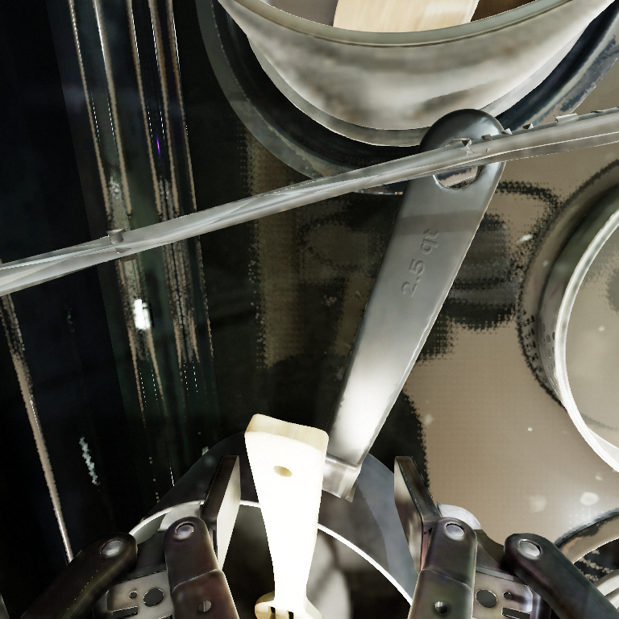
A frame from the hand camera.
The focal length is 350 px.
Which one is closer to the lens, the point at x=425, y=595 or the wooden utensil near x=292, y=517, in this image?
The point at x=425, y=595
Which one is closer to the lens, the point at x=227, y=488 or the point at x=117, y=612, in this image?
The point at x=117, y=612
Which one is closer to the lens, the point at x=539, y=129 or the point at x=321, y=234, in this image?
The point at x=539, y=129
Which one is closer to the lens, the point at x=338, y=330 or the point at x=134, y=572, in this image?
The point at x=134, y=572
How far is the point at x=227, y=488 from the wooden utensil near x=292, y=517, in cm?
3.9 centimetres
